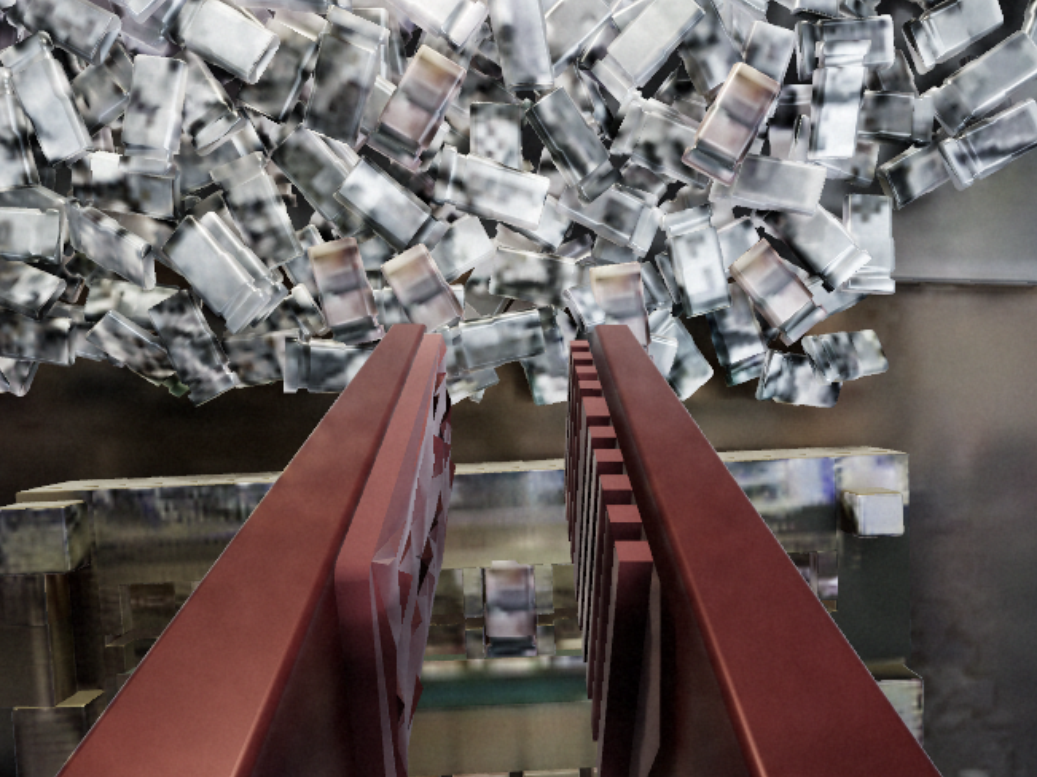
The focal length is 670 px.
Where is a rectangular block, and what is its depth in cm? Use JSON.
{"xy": [397, 128], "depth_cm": 10.2}
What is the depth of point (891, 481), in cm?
11.2
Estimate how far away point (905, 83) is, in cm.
11.7
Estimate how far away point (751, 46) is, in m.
0.11
